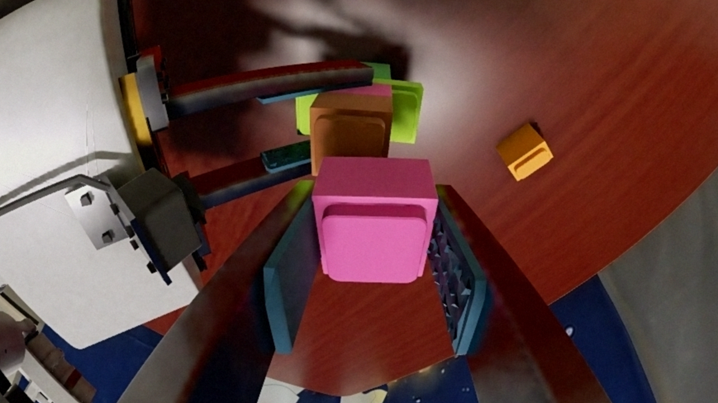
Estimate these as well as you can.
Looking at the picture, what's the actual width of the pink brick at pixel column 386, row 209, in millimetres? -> 31 mm
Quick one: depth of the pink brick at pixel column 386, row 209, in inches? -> 2.9 in
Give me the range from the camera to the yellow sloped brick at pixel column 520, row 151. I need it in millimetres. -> 183 mm
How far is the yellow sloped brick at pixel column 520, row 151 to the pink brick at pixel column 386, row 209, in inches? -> 6.0 in
